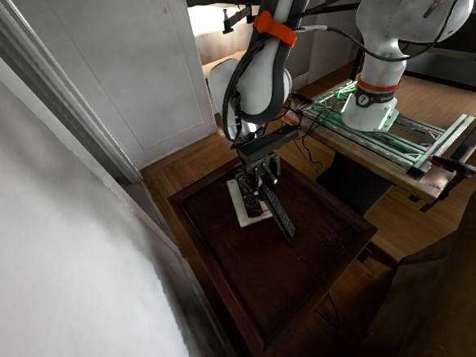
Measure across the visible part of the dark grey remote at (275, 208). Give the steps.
Physical size ≈ 17.4 cm
Opposite edges: (261, 184), (292, 237)
Size in the image = √((292 − 261)² + (237 − 184)²) = 61 px
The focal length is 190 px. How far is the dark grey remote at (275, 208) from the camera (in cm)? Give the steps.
Depth = focal length × physical size / size in the image = 190 × 17.4 / 61 = 54.2 cm
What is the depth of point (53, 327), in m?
0.170
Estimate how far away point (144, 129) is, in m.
1.546
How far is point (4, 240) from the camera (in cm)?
17.5
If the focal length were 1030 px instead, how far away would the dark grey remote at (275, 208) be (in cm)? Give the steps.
Depth = focal length × physical size / size in the image = 1030 × 17.4 / 61 = 293.8 cm
